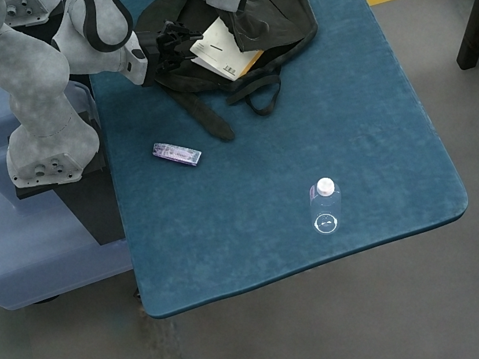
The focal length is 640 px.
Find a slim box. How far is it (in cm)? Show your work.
Location: (190, 154)
Endpoints: (153, 147), (200, 159)
Size in the image = sqrt((200 - 153)^2 + (159 - 147)^2) = 49 px
Physical size: about 11.5 cm
Depth = focal length * physical size / size in the image = 640 * 11.5 / 49 = 150.2 cm
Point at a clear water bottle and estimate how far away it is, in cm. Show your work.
Location: (331, 218)
Endpoints: (311, 208), (341, 208)
Size in the image = 341 - 311 = 30 px
Physical size: about 5.8 cm
Depth = focal length * physical size / size in the image = 640 * 5.8 / 30 = 123.7 cm
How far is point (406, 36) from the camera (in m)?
2.45
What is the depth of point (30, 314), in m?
2.21
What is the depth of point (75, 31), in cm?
133.2
